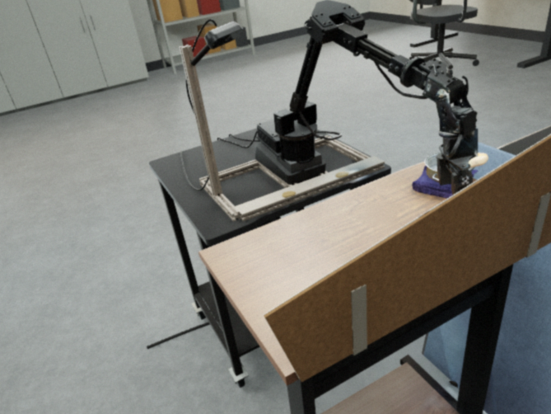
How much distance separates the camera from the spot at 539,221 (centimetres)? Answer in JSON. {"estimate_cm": 72.1}
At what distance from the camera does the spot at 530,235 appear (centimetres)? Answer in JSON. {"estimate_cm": 73.2}
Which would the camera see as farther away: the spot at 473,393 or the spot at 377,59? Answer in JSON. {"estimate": "spot at 473,393"}
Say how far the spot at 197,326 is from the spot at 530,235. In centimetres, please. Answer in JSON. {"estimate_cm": 122.4}
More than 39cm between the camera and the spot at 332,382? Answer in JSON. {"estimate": true}
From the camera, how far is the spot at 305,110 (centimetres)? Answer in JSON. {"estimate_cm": 103.3}
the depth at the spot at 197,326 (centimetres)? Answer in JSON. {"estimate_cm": 163.8}
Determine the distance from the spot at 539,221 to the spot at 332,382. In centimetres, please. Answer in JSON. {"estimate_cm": 44.3}
